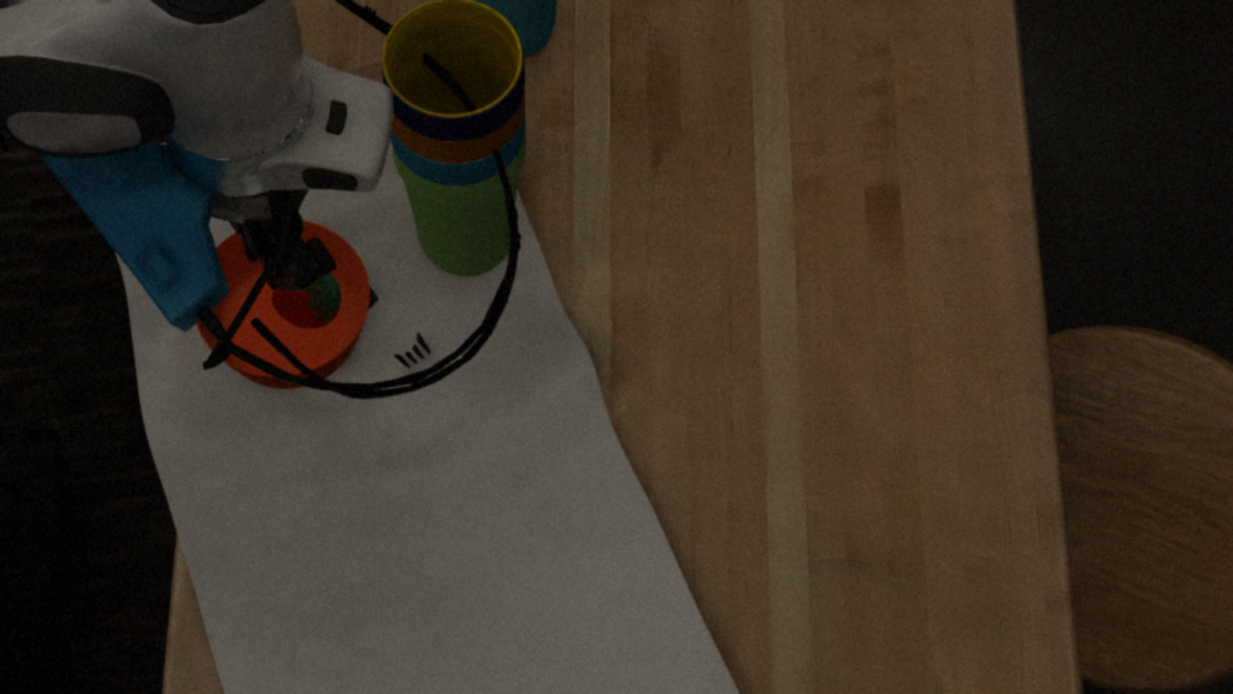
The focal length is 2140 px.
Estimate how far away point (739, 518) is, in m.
1.438
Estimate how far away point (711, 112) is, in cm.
157.3
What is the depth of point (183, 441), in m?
1.443
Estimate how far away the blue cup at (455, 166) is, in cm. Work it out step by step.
True size ≈ 6.5 cm
Endpoints: (395, 151), (493, 176)
Size in pixels = √((493 - 395)² + (176 - 151)²) = 101 px
Depth = focal length × true size / size in pixels = 2140 × 6.5 / 101 = 137.7 cm
